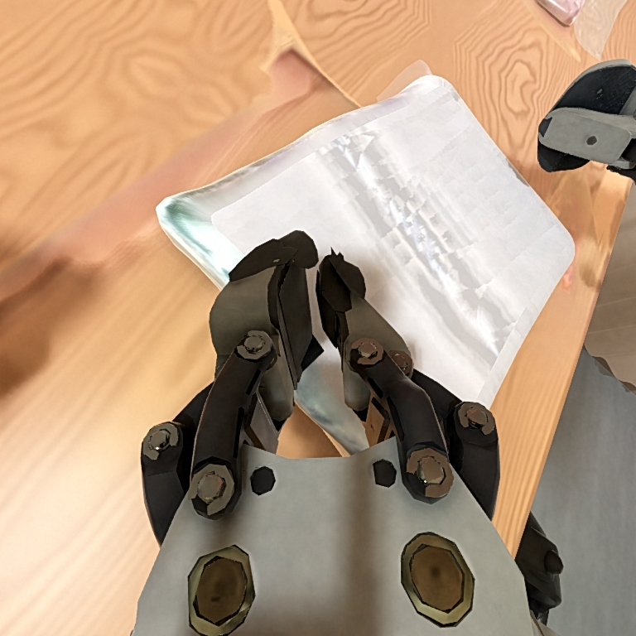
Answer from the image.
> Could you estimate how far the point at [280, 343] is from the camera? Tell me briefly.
Looking through the camera, the point at [280, 343] is about 9.0 cm away.
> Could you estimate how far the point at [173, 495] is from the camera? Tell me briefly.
Looking through the camera, the point at [173, 495] is about 7.1 cm away.
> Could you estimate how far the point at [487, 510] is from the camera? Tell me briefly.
Looking through the camera, the point at [487, 510] is about 6.7 cm away.
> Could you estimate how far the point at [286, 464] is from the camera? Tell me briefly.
Looking through the camera, the point at [286, 464] is about 6.8 cm away.
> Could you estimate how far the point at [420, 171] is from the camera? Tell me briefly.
Looking through the camera, the point at [420, 171] is about 22.7 cm away.
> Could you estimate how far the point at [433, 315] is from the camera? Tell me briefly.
Looking through the camera, the point at [433, 315] is about 20.4 cm away.
